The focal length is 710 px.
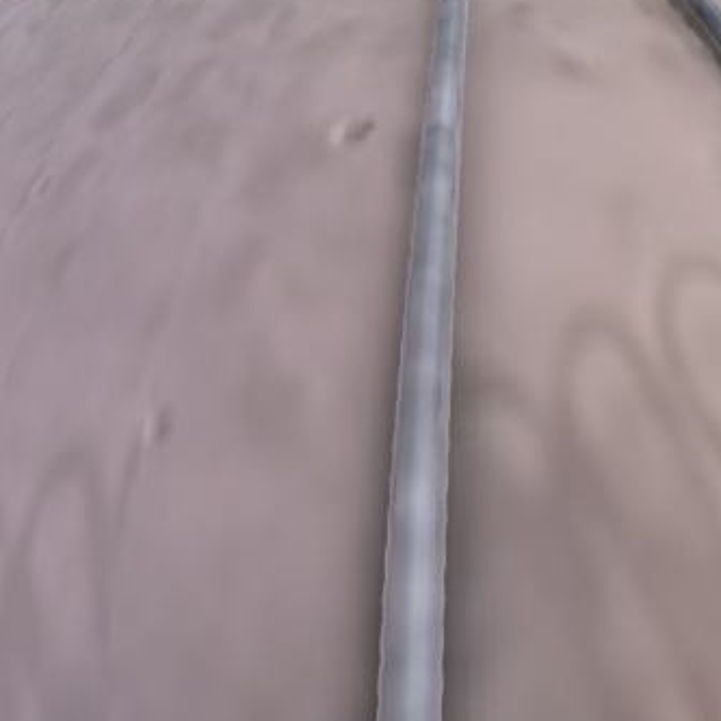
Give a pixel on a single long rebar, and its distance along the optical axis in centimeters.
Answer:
[425, 395], 10.7 centimeters

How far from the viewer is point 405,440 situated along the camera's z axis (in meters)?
0.10

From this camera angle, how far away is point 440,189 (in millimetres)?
132

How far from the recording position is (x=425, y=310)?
0.12m

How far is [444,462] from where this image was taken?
0.10m

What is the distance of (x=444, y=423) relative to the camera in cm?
10.7

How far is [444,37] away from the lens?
6.47 inches

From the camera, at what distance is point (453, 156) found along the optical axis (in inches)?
5.47

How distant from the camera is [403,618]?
0.291 ft
